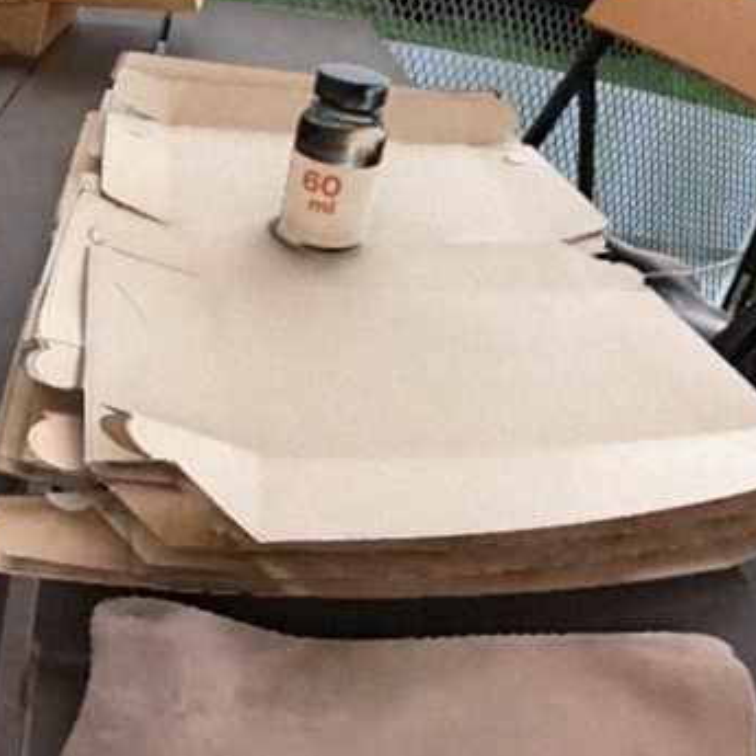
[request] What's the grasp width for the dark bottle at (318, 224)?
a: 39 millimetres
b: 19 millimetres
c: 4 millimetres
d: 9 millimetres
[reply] a
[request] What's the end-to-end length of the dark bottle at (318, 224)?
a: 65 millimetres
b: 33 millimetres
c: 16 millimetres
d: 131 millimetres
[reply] a
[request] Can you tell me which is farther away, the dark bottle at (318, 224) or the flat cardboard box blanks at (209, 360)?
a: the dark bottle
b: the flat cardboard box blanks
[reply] a
